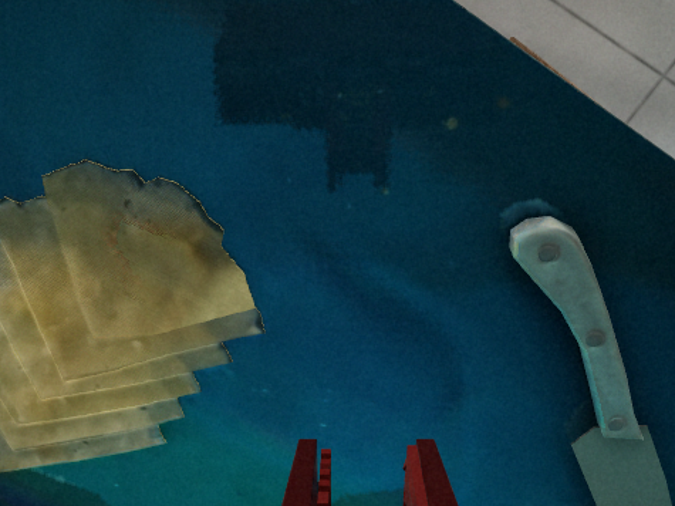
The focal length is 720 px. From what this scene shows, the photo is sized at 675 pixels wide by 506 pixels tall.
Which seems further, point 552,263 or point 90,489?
point 90,489

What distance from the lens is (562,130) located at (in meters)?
0.223

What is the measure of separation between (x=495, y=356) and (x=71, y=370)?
0.154 metres

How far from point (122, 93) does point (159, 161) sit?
0.024m

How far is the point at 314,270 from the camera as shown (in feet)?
0.808

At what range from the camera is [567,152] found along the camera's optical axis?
22.6 cm

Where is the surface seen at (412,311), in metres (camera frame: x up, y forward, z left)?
(-0.021, 0.253, -0.027)

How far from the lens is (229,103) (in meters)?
0.221

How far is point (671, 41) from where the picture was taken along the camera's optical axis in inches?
37.03

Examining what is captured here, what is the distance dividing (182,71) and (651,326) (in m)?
0.182

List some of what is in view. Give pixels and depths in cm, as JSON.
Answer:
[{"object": "fanned pale yellow sheets", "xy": [135, 246], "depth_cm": 24.2}, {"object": "kitchen knife", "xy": [638, 486], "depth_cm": 27.5}]

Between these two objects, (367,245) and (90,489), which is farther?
(90,489)

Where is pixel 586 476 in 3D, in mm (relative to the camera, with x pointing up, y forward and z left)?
(-87, 276, -96)

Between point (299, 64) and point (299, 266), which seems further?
point (299, 266)

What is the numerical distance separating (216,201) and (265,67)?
0.047 m

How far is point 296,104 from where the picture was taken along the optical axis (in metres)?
0.221

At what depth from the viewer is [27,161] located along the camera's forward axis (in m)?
0.231

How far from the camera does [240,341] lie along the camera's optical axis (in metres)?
0.259
